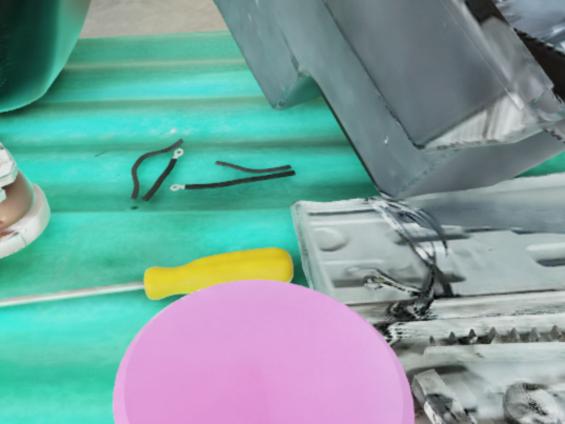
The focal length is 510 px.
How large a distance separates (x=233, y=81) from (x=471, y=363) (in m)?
0.463

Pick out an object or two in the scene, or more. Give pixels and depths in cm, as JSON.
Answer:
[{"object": "yellow handled screwdriver", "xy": [249, 269], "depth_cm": 34.4}]

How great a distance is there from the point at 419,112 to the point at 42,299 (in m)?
0.274

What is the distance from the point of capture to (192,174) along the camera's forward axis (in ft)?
1.605

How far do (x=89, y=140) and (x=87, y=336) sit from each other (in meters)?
0.280

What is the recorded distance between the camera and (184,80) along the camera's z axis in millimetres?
649

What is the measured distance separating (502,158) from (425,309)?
0.116 meters

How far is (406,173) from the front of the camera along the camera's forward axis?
356mm

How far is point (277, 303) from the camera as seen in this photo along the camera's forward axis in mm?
182

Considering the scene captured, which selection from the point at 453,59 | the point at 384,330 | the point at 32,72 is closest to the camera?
the point at 453,59

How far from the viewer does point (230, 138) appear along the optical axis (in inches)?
21.48

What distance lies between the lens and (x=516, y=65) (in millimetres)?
193

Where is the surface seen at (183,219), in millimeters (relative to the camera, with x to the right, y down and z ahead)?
(-83, 6, 428)

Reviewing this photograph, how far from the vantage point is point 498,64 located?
200 millimetres

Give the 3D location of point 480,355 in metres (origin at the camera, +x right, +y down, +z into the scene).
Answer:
(0.108, 0.078, 0.291)

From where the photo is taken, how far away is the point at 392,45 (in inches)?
9.70

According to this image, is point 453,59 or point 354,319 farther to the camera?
point 453,59

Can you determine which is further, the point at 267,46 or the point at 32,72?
the point at 32,72
